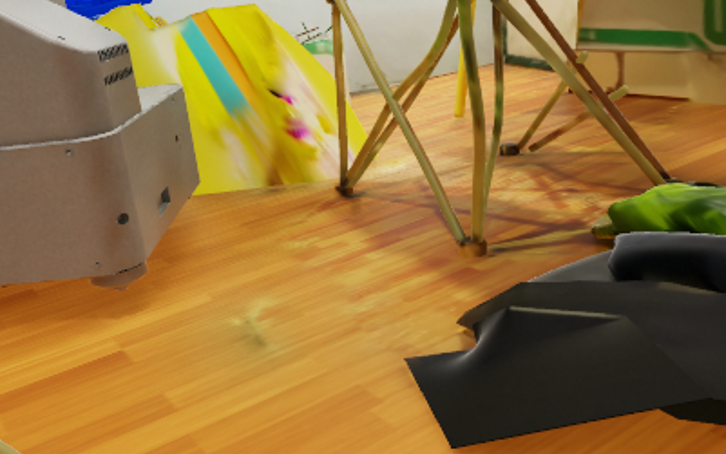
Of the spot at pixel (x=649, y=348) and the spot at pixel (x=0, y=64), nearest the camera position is the spot at pixel (x=649, y=348).
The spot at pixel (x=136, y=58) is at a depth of 134.9 cm.
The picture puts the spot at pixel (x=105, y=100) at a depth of 89.9 cm.
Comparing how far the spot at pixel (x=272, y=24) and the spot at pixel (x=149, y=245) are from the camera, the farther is the spot at pixel (x=272, y=24).
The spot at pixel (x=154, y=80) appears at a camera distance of 137.2 cm.
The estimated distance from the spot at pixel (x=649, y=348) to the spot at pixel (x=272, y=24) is 98.3 cm.
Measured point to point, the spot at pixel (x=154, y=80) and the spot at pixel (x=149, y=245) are 50.3 cm apart.
